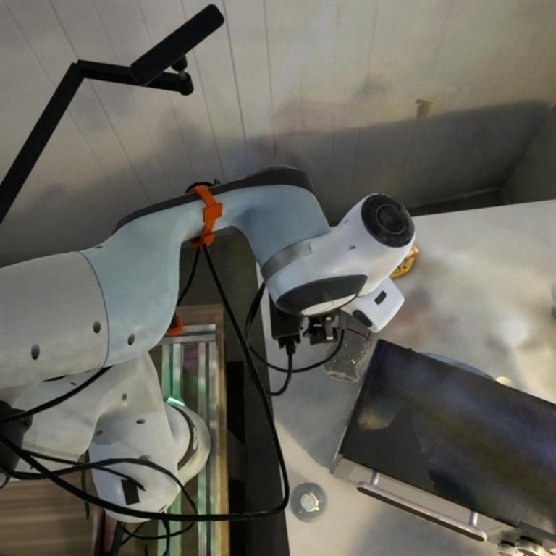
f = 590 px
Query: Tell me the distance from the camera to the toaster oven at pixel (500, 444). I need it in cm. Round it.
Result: 92
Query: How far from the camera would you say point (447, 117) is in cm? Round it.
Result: 168
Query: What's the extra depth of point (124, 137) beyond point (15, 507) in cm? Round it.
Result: 35
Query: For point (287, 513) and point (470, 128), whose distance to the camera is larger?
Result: point (470, 128)
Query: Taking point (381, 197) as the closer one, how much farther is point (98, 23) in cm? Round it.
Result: 49
